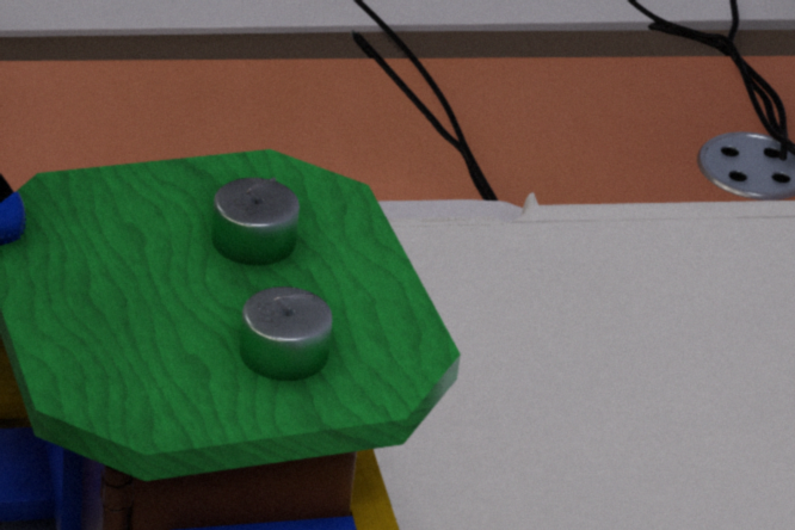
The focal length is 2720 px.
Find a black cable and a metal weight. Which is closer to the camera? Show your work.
Black cable: pixel (437, 124), depth ≈ 152.5 cm
Metal weight: pixel (277, 341), depth ≈ 73.3 cm
Comparison: 73.3 < 152.5
Closer: metal weight
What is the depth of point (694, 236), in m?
1.07
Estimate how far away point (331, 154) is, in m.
1.49
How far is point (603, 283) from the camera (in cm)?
104.0
